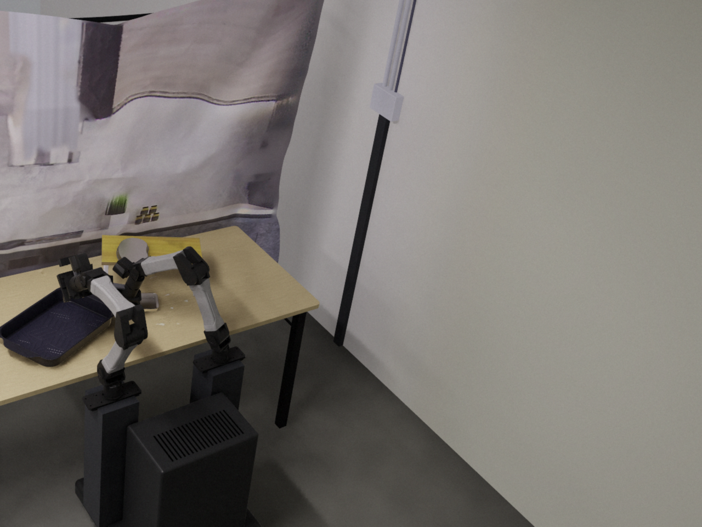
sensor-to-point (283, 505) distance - 3.91 m
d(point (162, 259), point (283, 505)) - 1.26 m
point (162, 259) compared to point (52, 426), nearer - point (162, 259)
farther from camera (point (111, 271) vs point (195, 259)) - point (111, 271)
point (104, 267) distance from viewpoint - 3.86 m
